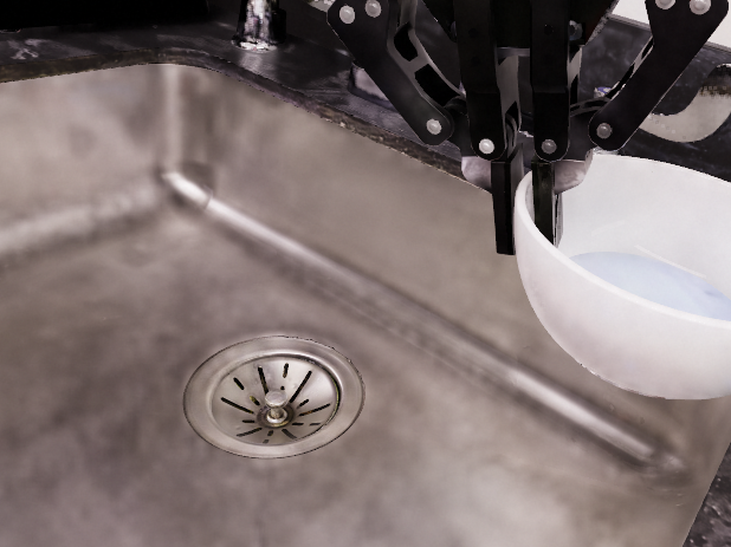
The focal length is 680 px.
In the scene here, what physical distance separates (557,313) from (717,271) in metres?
0.10

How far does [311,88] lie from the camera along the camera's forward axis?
568 millimetres

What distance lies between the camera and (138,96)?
0.62 meters

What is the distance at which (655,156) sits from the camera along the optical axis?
0.48 meters

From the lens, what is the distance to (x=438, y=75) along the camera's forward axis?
0.812ft

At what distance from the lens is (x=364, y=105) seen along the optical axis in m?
0.55

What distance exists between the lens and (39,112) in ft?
1.86

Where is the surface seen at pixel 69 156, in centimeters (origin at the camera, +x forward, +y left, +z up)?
(60.1, 23.1, 9.8)

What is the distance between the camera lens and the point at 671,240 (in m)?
0.28

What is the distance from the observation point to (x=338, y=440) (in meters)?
0.46

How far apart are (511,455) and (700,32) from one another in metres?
0.32

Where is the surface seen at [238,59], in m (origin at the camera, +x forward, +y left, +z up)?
(0.608, 0.105, 0.187)

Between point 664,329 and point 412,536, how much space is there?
24.9 centimetres
